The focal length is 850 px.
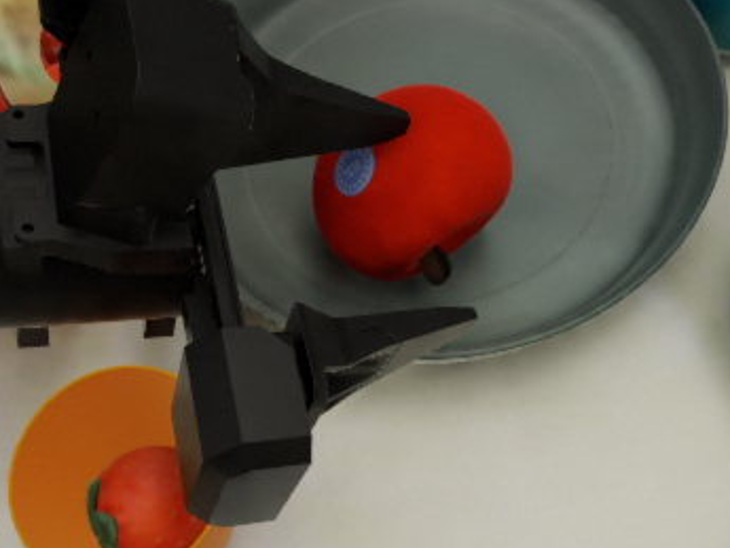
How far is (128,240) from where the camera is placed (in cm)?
22.6

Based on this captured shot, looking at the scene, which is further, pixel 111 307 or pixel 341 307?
pixel 341 307

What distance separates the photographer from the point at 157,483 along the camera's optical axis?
299 millimetres

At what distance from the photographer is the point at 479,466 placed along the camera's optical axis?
35.1cm

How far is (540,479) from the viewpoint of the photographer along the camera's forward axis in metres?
0.347

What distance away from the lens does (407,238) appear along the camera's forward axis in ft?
1.087

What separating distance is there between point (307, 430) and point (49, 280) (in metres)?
0.087

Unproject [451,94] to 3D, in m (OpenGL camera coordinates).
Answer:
(0.032, 0.069, -0.344)

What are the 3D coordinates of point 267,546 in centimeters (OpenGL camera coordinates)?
(-4.0, -11.3, -33.8)

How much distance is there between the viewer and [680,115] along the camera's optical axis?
16.10 inches

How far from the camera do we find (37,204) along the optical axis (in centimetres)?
22.7

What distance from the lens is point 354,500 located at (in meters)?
0.346

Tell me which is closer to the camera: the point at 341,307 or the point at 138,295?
the point at 138,295

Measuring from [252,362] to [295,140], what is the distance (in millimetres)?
125

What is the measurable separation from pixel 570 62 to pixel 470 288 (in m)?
0.131

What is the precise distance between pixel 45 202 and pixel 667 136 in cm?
29.1

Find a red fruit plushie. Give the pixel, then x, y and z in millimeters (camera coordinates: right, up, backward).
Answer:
[384, 206], at (6, 25, -328)

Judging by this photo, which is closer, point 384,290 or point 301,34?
point 384,290
